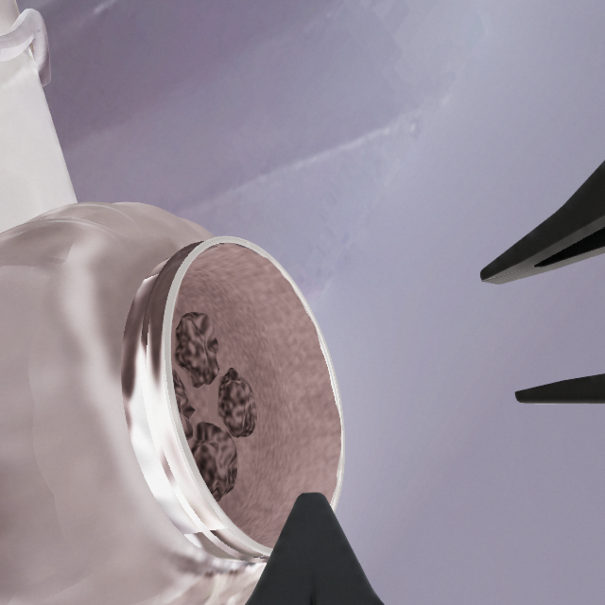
Q1. For this image, determine the depth of the surface at column 241, row 368. Measure in centimetres. Reply in plain English.
A1. The surface at column 241, row 368 appears at a camera distance of 23.7 centimetres.

Q2. Give me the direct distance from the surface at column 267, row 282 to the surface at column 18, row 38. Measure in centimetres. Reply in plain English.
A2. Measured in 3D, the distance from the surface at column 267, row 282 to the surface at column 18, row 38 is 21.7 centimetres.

Q3. If I drew a straight line from the surface at column 583, row 396 to the surface at column 294, row 336, how long would it be? Measure in centimetres. Reply in plain English.
A3. Between the surface at column 583, row 396 and the surface at column 294, row 336, the distance is 11.4 centimetres.

Q4. Measure how far the surface at column 242, row 507 and the surface at column 241, row 368 are from each other. Measure in centimetres. Reply in plain English.
A4. Between the surface at column 242, row 507 and the surface at column 241, row 368, the distance is 5.6 centimetres.

Q5. Depth estimate for the surface at column 583, row 396, please. Measure in centimetres. Reply in plain English.
A5. The distance from the camera to the surface at column 583, row 396 is 14.5 centimetres.

Q6. From where this photo was taken, how far away is the surface at column 294, row 336? Measure in centimetres. Reply in plain English.
A6. Looking through the camera, the surface at column 294, row 336 is about 23.0 centimetres away.

Q7. what is distance of the surface at column 267, row 282 to the camera
Measure in centimetres. Reply in plain English.
A7. Measured from the camera, the surface at column 267, row 282 is 21.8 centimetres away.

Q8. Please report the distance between the lens and the surface at column 242, row 507. Measure in centimetres. Reply in plain English.
A8. The camera depth at the surface at column 242, row 507 is 20.9 centimetres.

